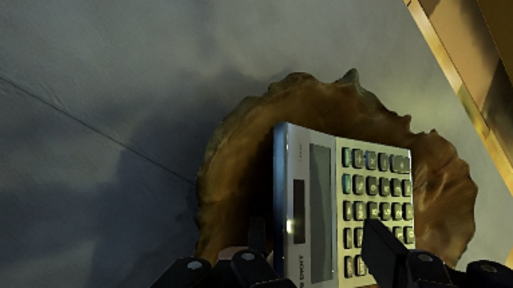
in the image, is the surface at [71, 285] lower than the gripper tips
Yes.
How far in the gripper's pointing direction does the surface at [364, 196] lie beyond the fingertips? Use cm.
6.4 cm from the fingertips.
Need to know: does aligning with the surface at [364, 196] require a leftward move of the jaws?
No
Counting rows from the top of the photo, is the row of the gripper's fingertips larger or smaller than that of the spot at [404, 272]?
The row number is smaller for the gripper's fingertips.
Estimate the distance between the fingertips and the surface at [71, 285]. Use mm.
Distance is 134 mm.
